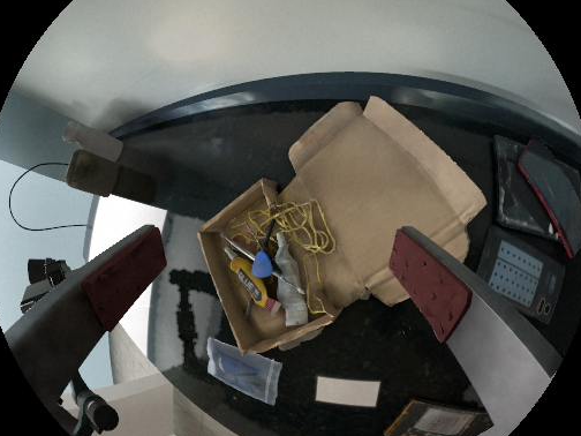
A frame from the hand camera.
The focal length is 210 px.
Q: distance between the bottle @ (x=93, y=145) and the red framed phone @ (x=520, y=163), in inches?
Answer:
Just about 39.9 in.
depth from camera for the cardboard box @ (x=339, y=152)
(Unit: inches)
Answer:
Its depth is about 9.0 in.
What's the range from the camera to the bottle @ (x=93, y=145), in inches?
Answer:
I'd say 18.6 in.
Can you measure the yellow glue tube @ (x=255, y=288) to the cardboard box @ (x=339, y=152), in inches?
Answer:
Approximately 7.2 in.
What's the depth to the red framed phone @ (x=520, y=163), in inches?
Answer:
The red framed phone @ (x=520, y=163) sits about 5.4 in away.
